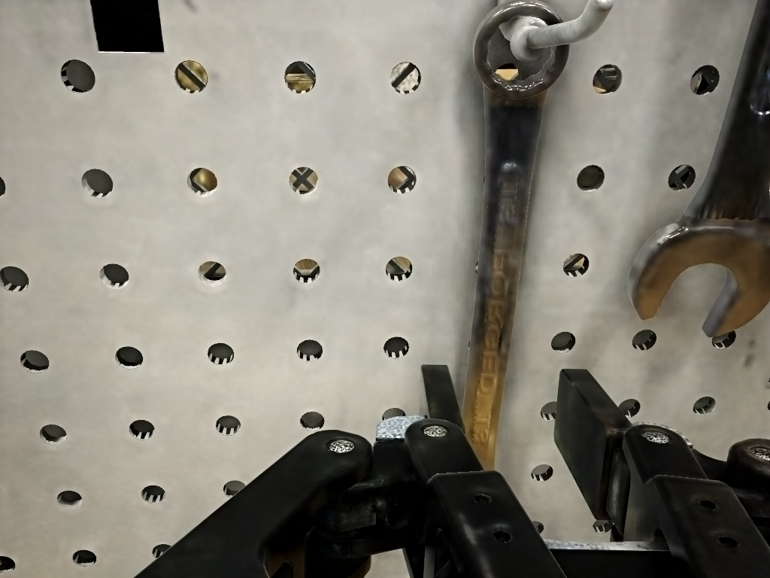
### how much to move the arm left or right and up or down so it lines up with pixel (536, 448)
(Unit: centimetres) Positive means right and up.
(1.8, -3.1)

### How far ahead, along the approach direction, is pixel (580, 299) from the gripper fingers? (Unit: centimetres)
2.0

### i need the depth for pixel (561, 353)
(Unit: centimetres)
19.4

